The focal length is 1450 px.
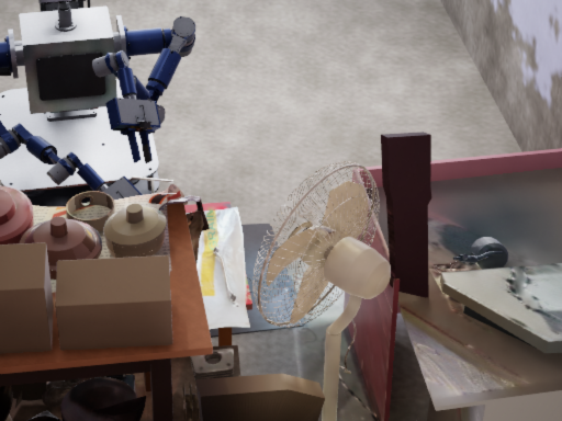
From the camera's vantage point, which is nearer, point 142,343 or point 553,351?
point 142,343

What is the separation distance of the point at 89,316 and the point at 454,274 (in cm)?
110.4

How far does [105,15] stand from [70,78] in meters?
0.228

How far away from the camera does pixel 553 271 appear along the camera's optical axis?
13.146 feet

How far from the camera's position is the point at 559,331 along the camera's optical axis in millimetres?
3831

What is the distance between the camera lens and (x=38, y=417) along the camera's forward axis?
372.0cm

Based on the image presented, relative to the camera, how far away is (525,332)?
3.843 metres

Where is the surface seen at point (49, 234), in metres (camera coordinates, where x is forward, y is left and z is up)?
(3.636, 0.581, -0.059)

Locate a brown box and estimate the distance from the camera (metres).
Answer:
(93, 297), 3.393 metres

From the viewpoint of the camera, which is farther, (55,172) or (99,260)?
(55,172)

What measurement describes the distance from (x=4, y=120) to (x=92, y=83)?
0.488 meters

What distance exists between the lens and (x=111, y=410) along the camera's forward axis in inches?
144.03

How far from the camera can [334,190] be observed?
362.4cm

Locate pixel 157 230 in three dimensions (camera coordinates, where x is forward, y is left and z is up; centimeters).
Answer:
(368.3, 31.5, -5.2)

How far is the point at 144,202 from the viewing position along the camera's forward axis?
3887 millimetres

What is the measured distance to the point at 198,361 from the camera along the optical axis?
4.232 meters

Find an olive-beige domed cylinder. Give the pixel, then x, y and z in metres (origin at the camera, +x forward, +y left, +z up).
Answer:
[138, 224], at (3.678, 0.362, -0.035)

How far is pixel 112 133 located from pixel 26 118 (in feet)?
1.001

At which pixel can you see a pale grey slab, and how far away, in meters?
[509, 295], 3.930 meters

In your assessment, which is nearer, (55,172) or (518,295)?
(518,295)

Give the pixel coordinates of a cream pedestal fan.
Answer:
[347,219]
